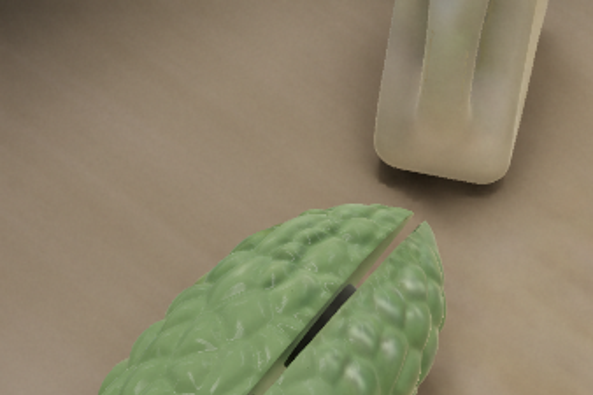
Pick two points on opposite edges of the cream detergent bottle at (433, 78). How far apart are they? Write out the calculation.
Real size: about 2.8 cm
Edge pixels: (382, 70), (526, 94)
Size in the image = sqrt((526 - 382)^2 + (94 - 70)^2) = 146 px
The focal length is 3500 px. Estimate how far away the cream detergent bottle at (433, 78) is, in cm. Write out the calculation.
Distance = focal length * real size / size in the image = 3500 * 2.8 / 146 = 67.1 cm
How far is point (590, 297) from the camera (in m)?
0.65
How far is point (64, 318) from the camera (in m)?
0.64
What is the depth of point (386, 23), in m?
0.70
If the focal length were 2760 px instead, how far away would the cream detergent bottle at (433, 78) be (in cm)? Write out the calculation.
Distance = focal length * real size / size in the image = 2760 * 2.8 / 146 = 52.9 cm
